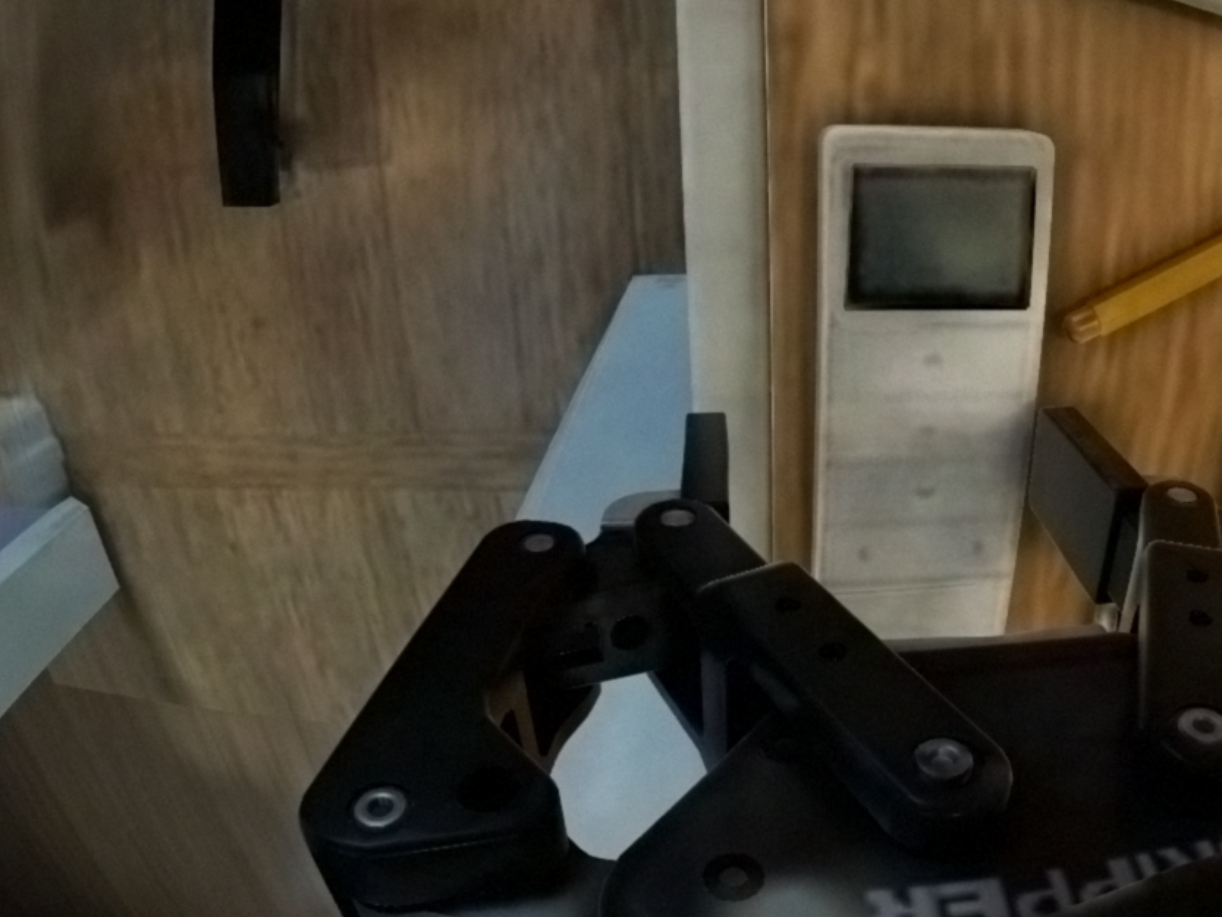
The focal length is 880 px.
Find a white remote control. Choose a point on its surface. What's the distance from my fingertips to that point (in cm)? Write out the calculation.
Where the fingertips would meet: at (880, 445), depth ≈ 16.9 cm
White remote control: at (898, 436), depth ≈ 16.9 cm
Forward = object depth - fingertip depth = 16.9 - 16.9 = 0.0 cm
Right of the fingertips ≈ 0.4 cm
Down from the fingertips ≈ -0.2 cm
Distance = √(forward² + right² + down²) = √(0.0² + 0.4² + (-0.2)²) = 0.4 cm
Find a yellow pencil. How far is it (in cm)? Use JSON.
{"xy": [1174, 283], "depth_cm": 16.5}
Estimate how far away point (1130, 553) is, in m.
0.124
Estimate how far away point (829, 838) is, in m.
0.068
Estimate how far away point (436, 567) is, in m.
1.058
